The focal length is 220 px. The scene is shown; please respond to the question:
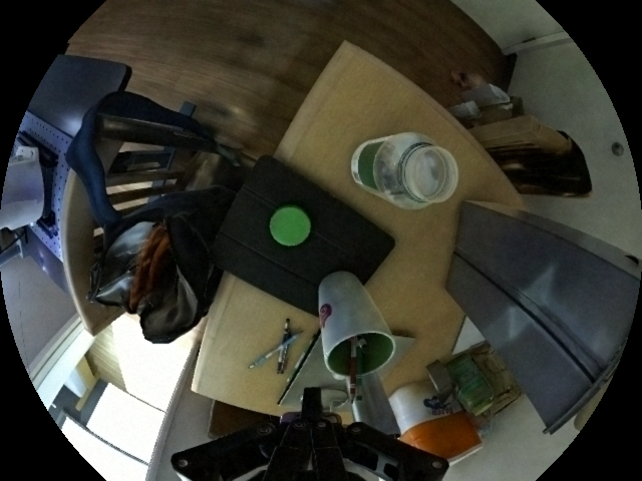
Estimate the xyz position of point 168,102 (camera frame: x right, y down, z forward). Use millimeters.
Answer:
(-809, -729, 816)

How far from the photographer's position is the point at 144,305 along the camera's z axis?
34.7cm

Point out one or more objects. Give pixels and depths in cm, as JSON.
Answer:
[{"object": "backpack", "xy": [171, 230], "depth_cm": 26.8}, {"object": "gray tall bin", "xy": [522, 290], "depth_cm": 20.5}, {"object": "jar", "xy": [387, 165], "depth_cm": 18.4}, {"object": "white mug", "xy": [340, 302], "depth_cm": 27.0}, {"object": "black tablet case", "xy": [354, 241], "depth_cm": 34.2}]

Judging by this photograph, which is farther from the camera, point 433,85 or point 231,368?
point 433,85

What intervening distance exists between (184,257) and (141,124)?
216 mm

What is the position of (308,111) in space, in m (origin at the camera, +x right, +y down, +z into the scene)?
(-0.018, -0.184, 0.280)

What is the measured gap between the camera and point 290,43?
79.3cm

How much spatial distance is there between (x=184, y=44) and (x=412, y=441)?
1899 millimetres

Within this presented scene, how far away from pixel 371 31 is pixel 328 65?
1040 millimetres

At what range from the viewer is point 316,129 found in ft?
0.949

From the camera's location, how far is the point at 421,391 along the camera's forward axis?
513 millimetres

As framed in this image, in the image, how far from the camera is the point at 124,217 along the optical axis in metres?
0.228

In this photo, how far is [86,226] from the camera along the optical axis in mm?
233

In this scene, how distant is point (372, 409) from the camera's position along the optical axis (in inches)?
12.20

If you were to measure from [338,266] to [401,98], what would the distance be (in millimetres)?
289

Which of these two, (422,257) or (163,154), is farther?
(163,154)

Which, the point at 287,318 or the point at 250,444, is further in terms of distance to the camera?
the point at 287,318

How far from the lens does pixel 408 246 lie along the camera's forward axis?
370 millimetres
